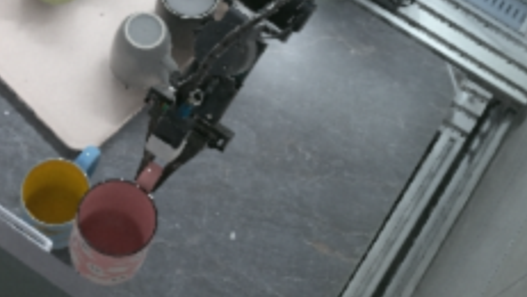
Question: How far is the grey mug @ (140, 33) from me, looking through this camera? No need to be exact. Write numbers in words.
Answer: one hundred seventy-six centimetres

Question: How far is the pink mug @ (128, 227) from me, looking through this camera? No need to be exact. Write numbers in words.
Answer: one hundred fifty-seven centimetres

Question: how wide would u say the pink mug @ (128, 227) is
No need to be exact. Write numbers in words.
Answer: nine centimetres

